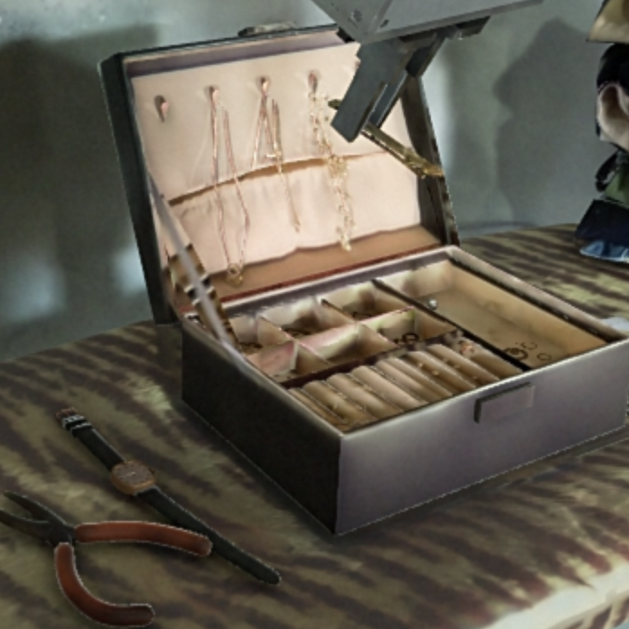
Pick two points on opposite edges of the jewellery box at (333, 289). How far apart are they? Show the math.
Physical span ≈ 31.0 cm
Edges: (114, 54), (504, 472)
Apparent span = √((504 - 114)² + (472 - 54)²) = 572 px
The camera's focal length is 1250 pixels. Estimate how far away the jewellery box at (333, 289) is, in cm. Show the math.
Depth = focal length × physical span / apparent span = 1250 × 31.0 / 572 = 67.7 cm
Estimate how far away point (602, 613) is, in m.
0.565
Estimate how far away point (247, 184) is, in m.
0.729
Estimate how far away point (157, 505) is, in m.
0.613
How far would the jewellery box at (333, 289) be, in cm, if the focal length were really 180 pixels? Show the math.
Depth = focal length × physical span / apparent span = 180 × 31.0 / 572 = 9.8 cm
